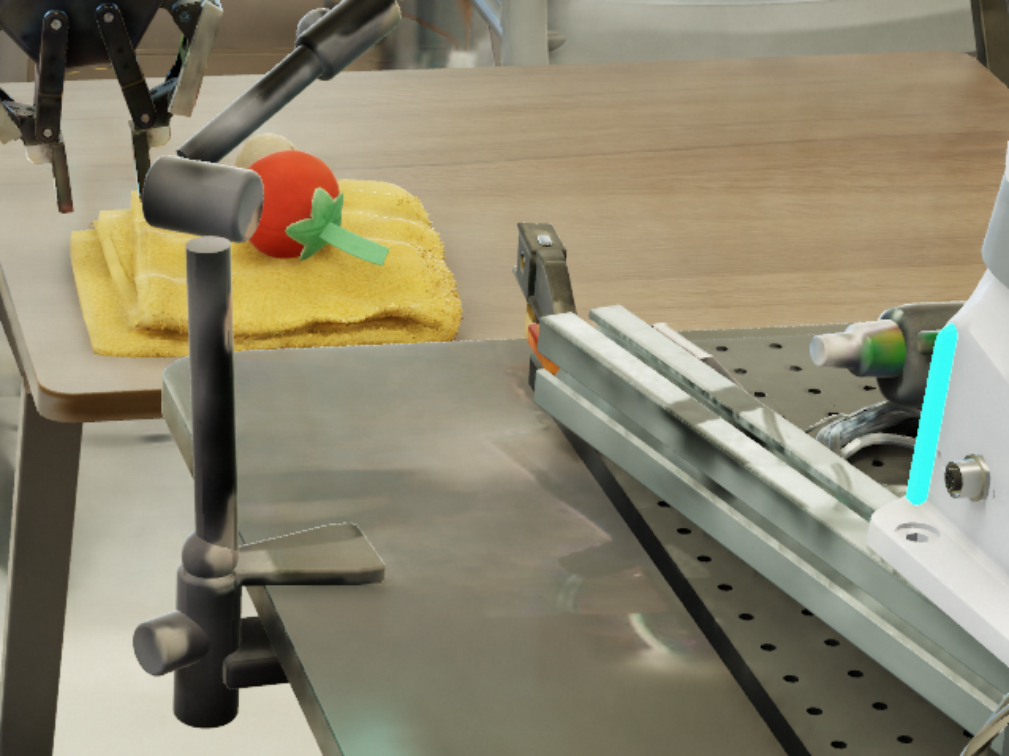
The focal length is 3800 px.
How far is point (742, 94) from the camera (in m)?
2.238
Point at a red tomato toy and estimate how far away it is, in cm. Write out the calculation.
Pixel: (309, 209)
Edges: (316, 252), (321, 160)
Size in pixels = √((321 - 316)² + (252 - 160)²) = 92 px
Actual size ≈ 4.6 cm
Distance = focal length · actual size / size in pixels = 3800 · 4.6 / 92 = 190.0 cm
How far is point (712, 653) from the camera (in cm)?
142.6
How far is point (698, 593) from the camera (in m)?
1.446
